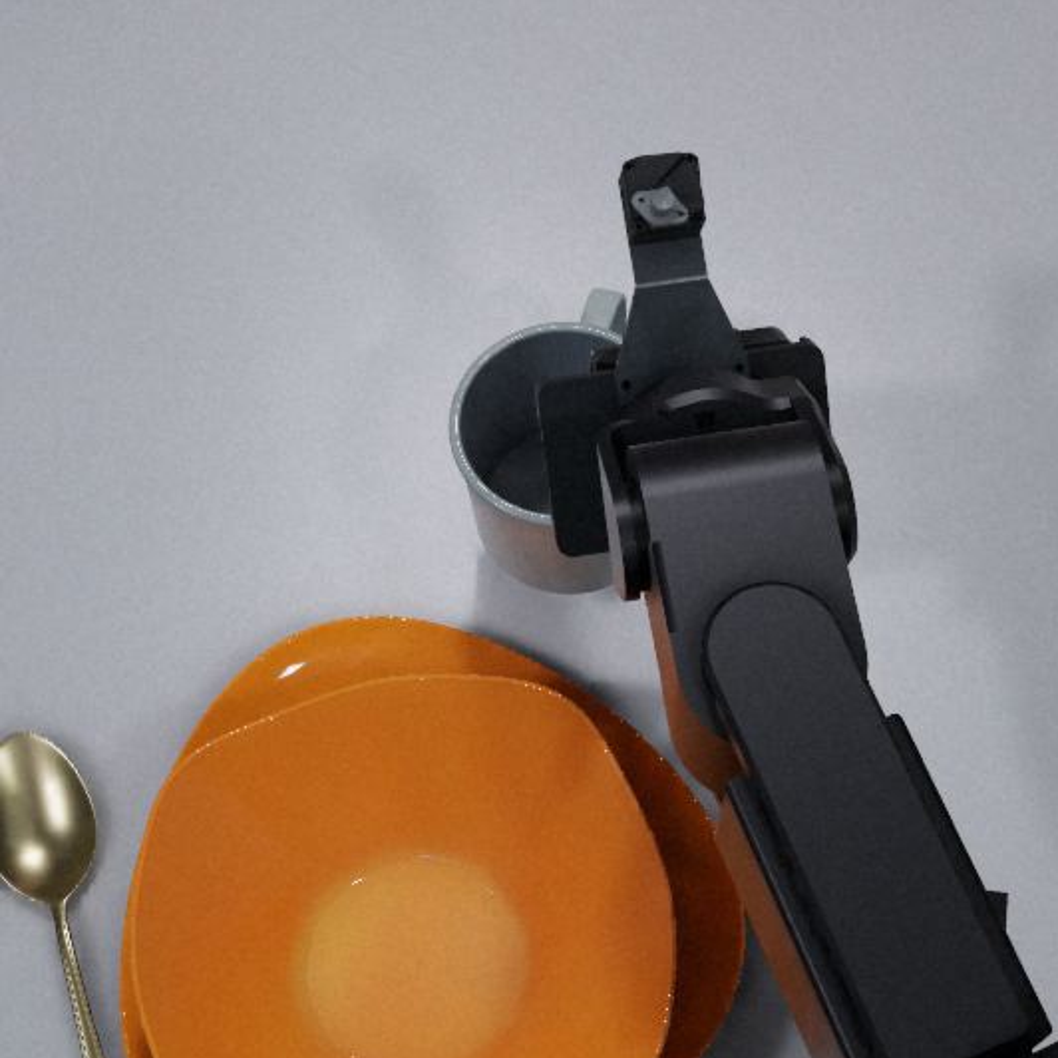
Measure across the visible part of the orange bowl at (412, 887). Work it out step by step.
Physical size ≈ 20.0 cm
Opposite edges: (131, 906), (674, 906)
Size in pixels = 674 - 131 = 543 px
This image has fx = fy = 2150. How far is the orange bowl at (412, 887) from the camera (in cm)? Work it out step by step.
Depth = focal length · physical size / size in pixels = 2150 · 20.0 / 543 = 79.2 cm
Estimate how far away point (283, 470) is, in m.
0.94
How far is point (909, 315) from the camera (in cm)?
98.5
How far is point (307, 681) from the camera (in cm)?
88.4
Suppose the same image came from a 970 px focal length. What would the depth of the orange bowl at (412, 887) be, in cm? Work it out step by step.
Depth = focal length · physical size / size in pixels = 970 · 20.0 / 543 = 35.7 cm
